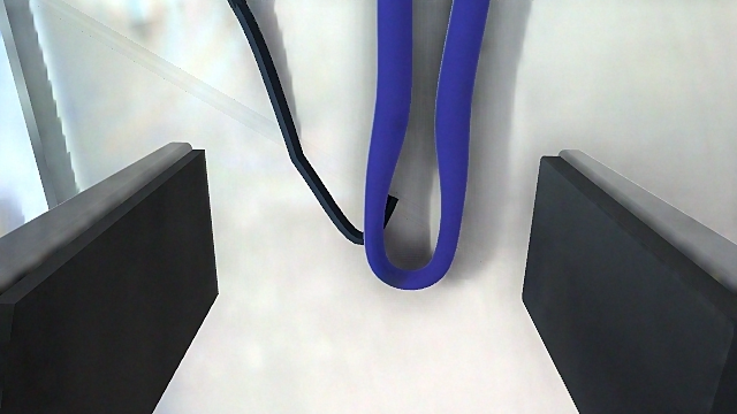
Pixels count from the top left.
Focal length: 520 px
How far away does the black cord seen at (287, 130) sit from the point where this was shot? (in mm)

128 millimetres

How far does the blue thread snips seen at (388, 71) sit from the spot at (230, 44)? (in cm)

4.0 centimetres

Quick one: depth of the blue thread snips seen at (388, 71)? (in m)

0.120 metres

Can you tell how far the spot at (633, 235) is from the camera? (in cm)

5.7 centimetres

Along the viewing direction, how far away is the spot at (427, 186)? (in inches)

5.1 inches

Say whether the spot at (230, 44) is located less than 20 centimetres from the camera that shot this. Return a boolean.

True

